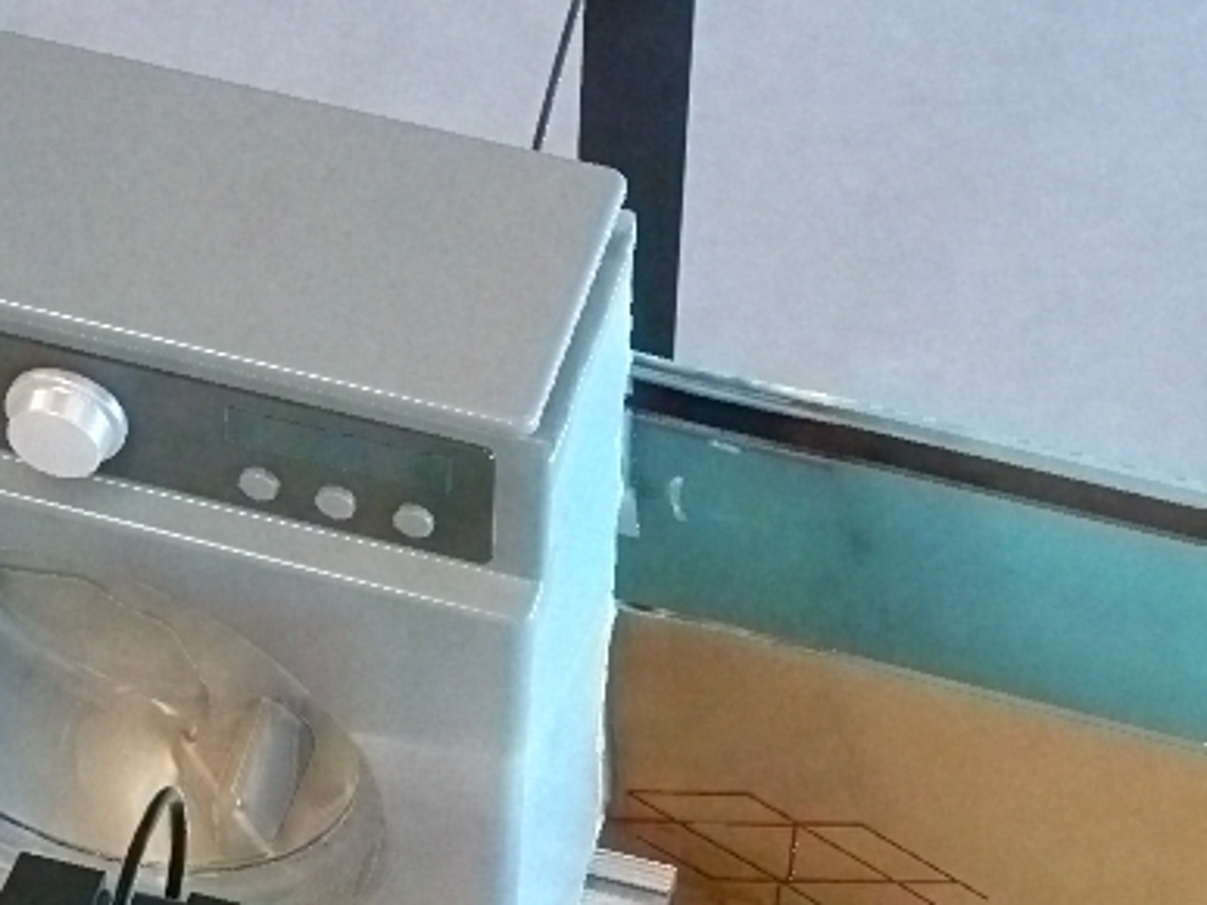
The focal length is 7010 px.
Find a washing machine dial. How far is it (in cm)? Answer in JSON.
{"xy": [70, 435], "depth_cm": 277.0}
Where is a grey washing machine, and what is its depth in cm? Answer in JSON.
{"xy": [304, 438], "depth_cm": 275.4}
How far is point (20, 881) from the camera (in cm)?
262.5
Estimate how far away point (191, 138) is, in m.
2.812
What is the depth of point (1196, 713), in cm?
314.4
